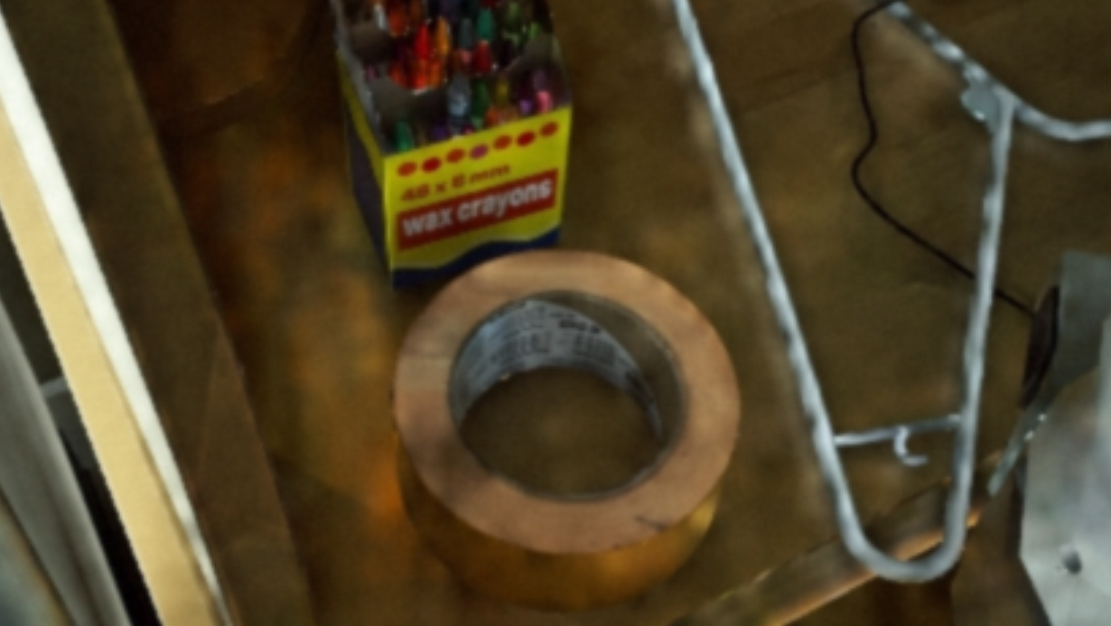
The true width of the tape roll is 11.5 centimetres.
